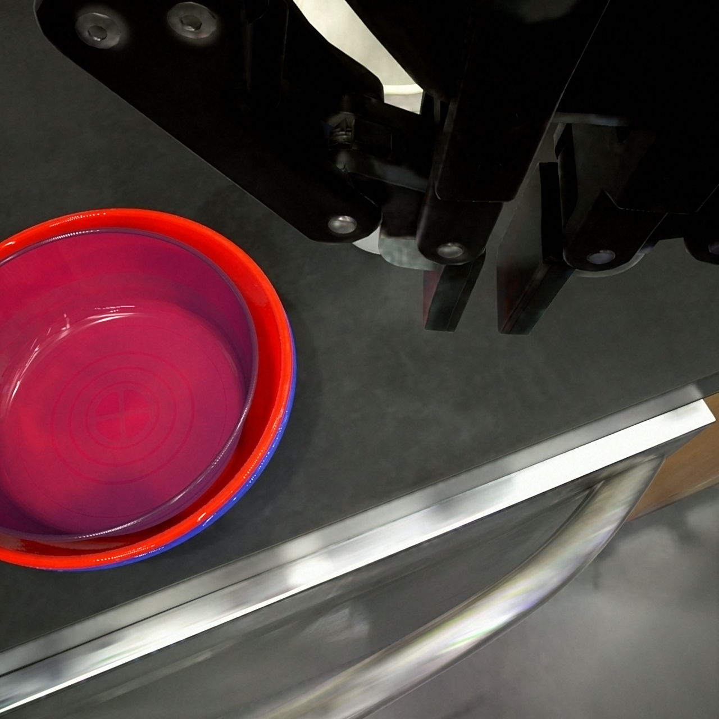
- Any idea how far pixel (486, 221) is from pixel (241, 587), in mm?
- 253 mm
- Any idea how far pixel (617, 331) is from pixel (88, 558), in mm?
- 233 mm
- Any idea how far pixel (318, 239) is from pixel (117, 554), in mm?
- 157 mm
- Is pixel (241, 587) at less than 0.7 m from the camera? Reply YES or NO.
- YES
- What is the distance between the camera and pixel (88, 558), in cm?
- 23.5 cm
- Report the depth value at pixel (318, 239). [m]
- 0.121 m
